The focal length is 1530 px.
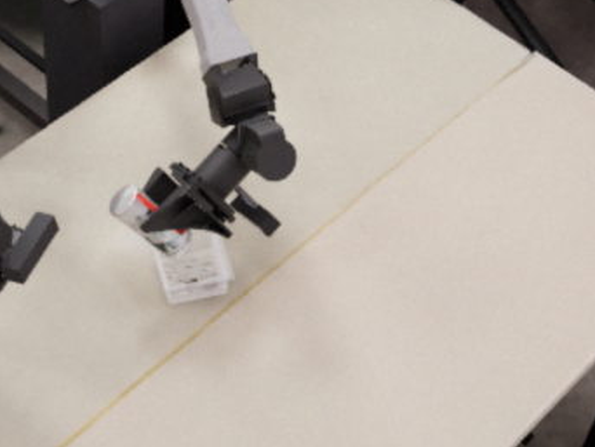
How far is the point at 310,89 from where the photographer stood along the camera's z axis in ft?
7.73

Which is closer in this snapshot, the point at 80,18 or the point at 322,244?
the point at 322,244

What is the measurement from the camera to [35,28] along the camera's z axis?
345.9 cm

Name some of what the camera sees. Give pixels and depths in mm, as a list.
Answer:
- shiny cylindrical container (138, 211): 1974 mm

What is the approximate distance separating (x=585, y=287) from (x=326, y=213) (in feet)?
1.26

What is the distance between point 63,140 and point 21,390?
1.417 ft

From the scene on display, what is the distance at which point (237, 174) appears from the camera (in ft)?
6.64

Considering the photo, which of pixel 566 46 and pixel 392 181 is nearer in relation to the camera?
pixel 392 181

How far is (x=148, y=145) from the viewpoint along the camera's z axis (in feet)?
7.41

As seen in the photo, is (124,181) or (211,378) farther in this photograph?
(124,181)

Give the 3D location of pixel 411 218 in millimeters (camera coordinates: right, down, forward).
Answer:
(165, -8, 2215)

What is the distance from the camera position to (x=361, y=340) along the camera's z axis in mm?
2076

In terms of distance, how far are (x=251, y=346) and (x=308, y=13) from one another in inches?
25.60

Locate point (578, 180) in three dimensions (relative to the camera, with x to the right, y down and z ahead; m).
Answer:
(0.419, -0.065, 2.288)

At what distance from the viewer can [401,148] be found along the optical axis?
7.535 ft

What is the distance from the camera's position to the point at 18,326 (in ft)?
6.71

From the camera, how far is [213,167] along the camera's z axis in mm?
2017

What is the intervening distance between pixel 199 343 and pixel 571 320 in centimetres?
51.8
